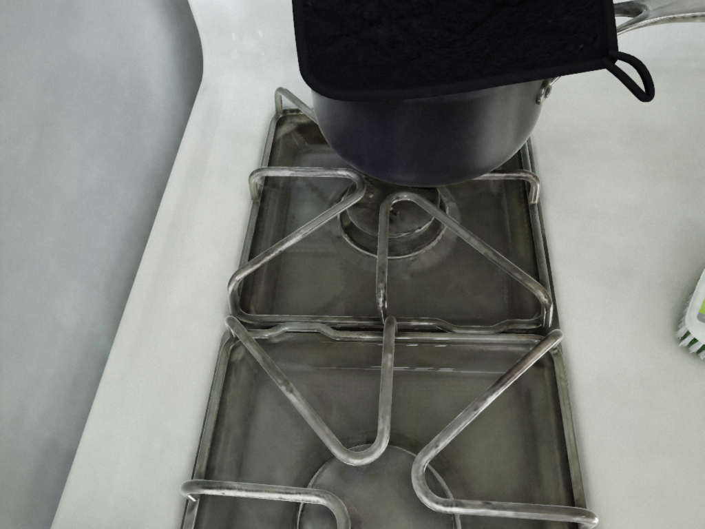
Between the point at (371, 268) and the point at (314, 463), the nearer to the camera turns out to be the point at (314, 463).
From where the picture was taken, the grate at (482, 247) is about 35.0 centimeters away.
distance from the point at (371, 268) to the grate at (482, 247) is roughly 9.6 centimeters
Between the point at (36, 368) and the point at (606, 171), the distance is 42.6 centimeters.
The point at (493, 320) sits 38.5 centimeters from the camera.
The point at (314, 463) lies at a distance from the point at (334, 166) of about 25.3 centimeters.
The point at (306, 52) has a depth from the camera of 30.7 centimeters.
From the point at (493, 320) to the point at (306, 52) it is 21.7 centimeters.
